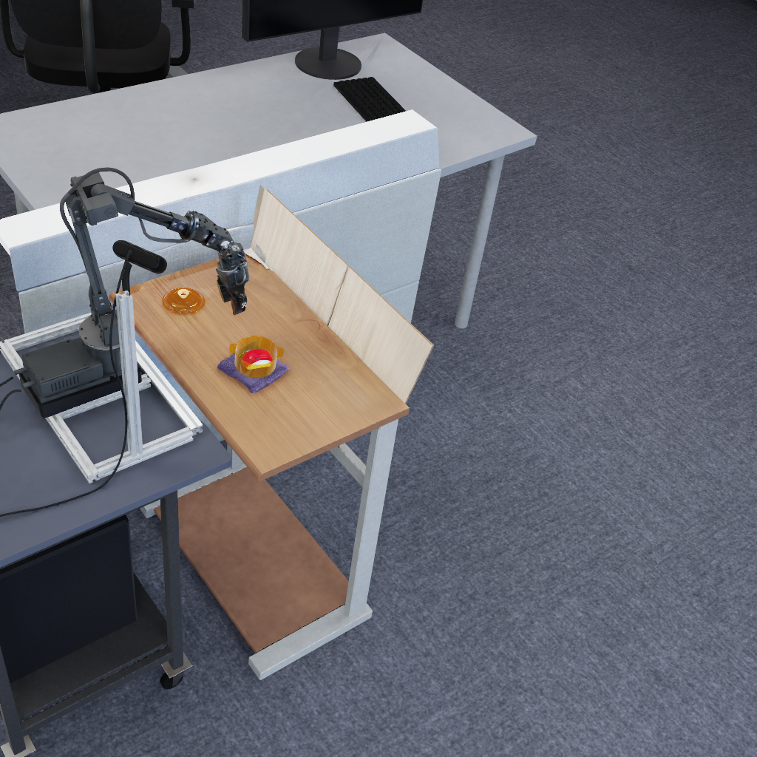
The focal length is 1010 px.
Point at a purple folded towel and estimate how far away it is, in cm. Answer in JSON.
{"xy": [228, 364], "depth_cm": 199.2}
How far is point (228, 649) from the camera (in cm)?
234.8
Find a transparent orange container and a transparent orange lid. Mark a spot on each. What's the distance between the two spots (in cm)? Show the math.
Transparent orange container: pixel (261, 344), depth ≈ 201.5 cm
Transparent orange lid: pixel (186, 296), depth ≈ 212.1 cm
Offset in the image plane ≈ 19.8 cm
Depth offset = 212.1 − 201.5 = 10.6 cm
Straight-line distance = √(offset in the image plane² + depth offset²) = √(19.8² + 10.6²) = 22.5 cm
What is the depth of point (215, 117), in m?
2.733
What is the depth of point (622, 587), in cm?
260.7
